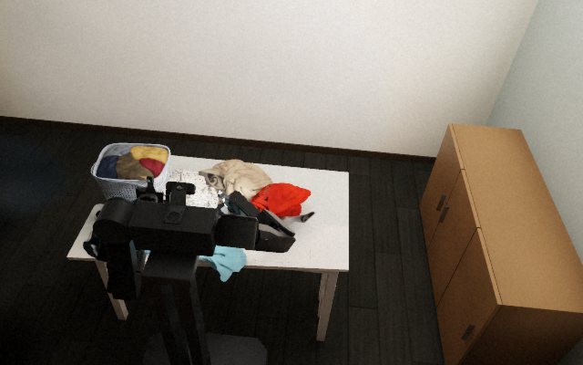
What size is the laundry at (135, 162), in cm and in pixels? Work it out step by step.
True size ≈ 30.7 cm
Edge pixels: (100, 162), (165, 162)
Apparent size = 165 - 100 = 65 px
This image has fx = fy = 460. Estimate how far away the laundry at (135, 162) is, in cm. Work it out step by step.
Depth = focal length * true size / apparent size = 460 * 30.7 / 65 = 217.3 cm
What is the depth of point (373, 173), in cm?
369.9
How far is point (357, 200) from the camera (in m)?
3.474
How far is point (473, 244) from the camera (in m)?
2.289
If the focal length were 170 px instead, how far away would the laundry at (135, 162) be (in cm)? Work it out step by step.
Depth = focal length * true size / apparent size = 170 * 30.7 / 65 = 80.3 cm
